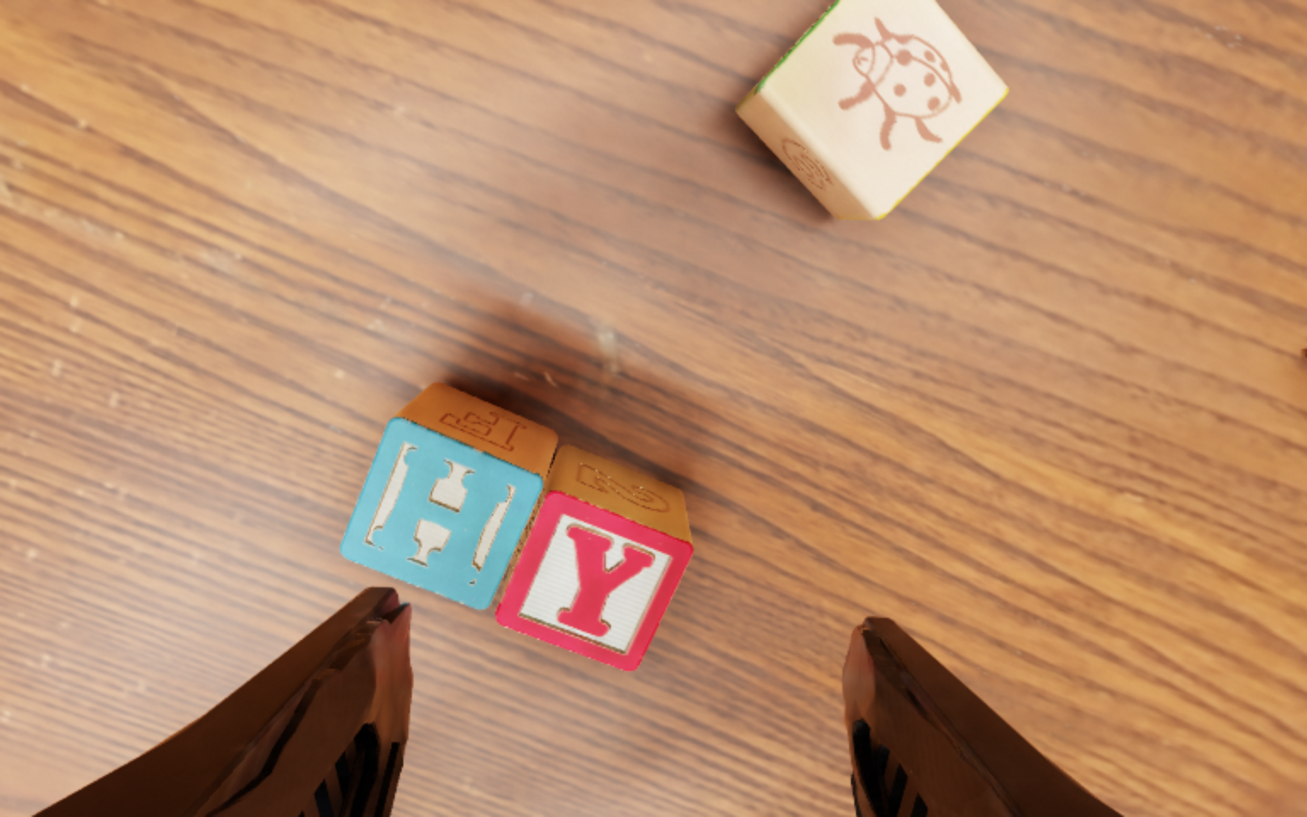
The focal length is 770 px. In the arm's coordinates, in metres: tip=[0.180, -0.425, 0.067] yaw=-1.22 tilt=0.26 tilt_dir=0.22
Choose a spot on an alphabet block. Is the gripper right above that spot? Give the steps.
Alphabet block: pixel (610, 519)
Where the gripper would land: (627, 455)
Offset right in the picture ≈ -0.003 m
Offset up in the picture ≈ -0.003 m
Picture right, in the arm's axes = (cos(yaw), sin(yaw)) = (cos(-1.22), sin(-1.22)) = (0.344, -0.939)
Picture up, in the arm's axes = (-sin(yaw), cos(yaw)) = (0.939, 0.344)
Move = offset right · picture right + offset up · picture up = -0.003 · (0.344, -0.939) + (-0.003) · (0.939, 0.344) = (-0.004, 0.002) m
Goal = tip + move = (0.180, -0.425) + (-0.004, 0.002) = (0.176, -0.423) m
Length of the move = √((-0.004)² + 0.002²) = 0.004 m
Lined up (within 0.02 m)? 0.004 < 0.02, so yes
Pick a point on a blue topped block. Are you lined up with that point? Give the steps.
Blue topped block: pixel (473, 470)
Where the gripper would land: (627, 455)
Offset right in the picture ≈ -0.028 m
Offset up in the picture ≈ 0.005 m
Picture right, in the arm's axes = (cos(yaw), sin(yaw)) = (cos(-1.22), sin(-1.22)) = (0.344, -0.939)
Picture up, in the arm's axes = (-sin(yaw), cos(yaw)) = (0.939, 0.344)
Move = offset right · picture right + offset up · picture up = -0.028 · (0.344, -0.939) + 0.005 · (0.939, 0.344) = (-0.005, 0.028) m
Goal = tip + move = (0.180, -0.425) + (-0.005, 0.028) = (0.175, -0.397) m
Length of the move = √((-0.005)² + 0.028²) = 0.028 m
Lined up (within 0.02 m)? 0.028 ≥ 0.02, so no
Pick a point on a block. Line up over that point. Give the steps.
Block: pixel (902, 109)
Where the gripper would land: (627, 455)
Offset right in the picture ≈ 0.042 m
Offset up in the picture ≈ 0.071 m
Picture right, in the arm's axes = (cos(yaw), sin(yaw)) = (cos(-1.22), sin(-1.22)) = (0.344, -0.939)
Picture up, in the arm's axes = (-sin(yaw), cos(yaw)) = (0.939, 0.344)
Move = offset right · picture right + offset up · picture up = 0.042 · (0.344, -0.939) + 0.071 · (0.939, 0.344) = (0.081, -0.015) m
Goal = tip + move = (0.180, -0.425) + (0.081, -0.015) = (0.261, -0.440) m
Length of the move = √(0.081² + (-0.015)²) = 0.082 m
Lined up to begin with (within 0.02 m)? 0.082 ≥ 0.02, so no
